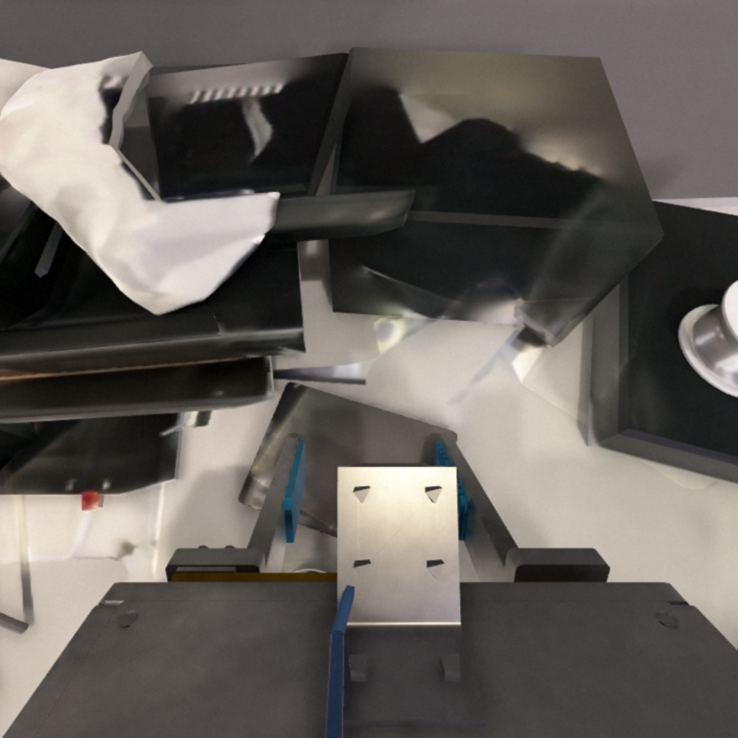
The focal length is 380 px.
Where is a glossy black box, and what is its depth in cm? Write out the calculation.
Position in the image: (494, 149)
Edge pixels: (329, 191), (654, 205)
Size in the image = √((654 - 329)² + (205 - 191)²) = 325 px
Actual size ≈ 15.0 cm
Depth = focal length × actual size / size in the image = 380 × 15.0 / 325 = 17.5 cm
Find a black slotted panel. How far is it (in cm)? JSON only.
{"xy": [291, 128], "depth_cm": 17.3}
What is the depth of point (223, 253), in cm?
15.5
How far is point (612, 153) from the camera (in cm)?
18.8
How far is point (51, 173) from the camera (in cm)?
13.7
